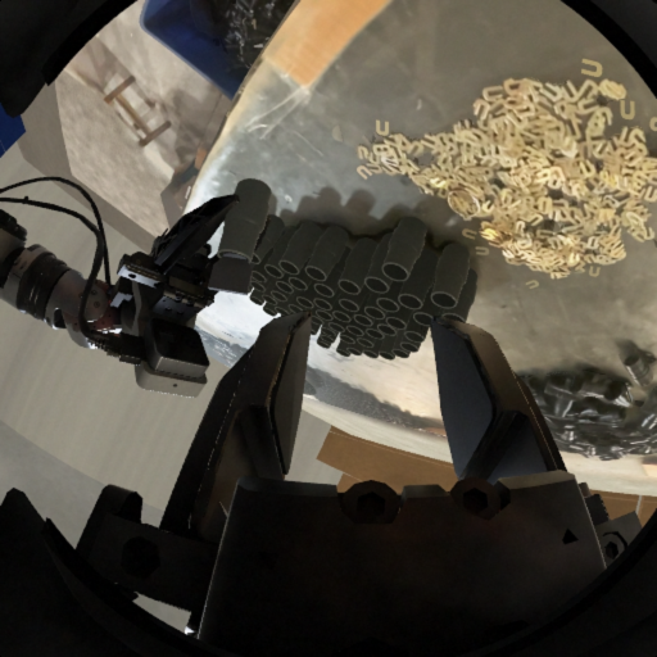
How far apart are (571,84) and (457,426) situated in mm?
167

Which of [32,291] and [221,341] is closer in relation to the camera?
[32,291]

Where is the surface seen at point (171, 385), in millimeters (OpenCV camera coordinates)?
(-102, 37, 188)

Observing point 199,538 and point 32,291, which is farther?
point 32,291

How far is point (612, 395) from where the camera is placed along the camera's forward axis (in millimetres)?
270

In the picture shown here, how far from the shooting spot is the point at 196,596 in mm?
24

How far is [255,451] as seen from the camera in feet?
0.202

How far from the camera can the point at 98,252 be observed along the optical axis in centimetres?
23.3

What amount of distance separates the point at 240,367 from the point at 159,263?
0.167 metres

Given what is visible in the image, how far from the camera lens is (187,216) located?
0.180 metres

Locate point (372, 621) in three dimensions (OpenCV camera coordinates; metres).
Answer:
(0.003, 0.020, 0.015)

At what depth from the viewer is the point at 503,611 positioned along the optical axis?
0.047 ft

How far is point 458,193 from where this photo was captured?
0.614 ft

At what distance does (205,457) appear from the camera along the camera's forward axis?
5.2 cm

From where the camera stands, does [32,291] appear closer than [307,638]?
No

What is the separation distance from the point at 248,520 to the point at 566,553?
28mm

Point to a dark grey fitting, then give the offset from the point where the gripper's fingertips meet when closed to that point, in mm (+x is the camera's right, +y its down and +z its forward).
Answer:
[297,261], offset (-43, -58, 177)

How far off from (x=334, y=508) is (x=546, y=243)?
8.95 inches
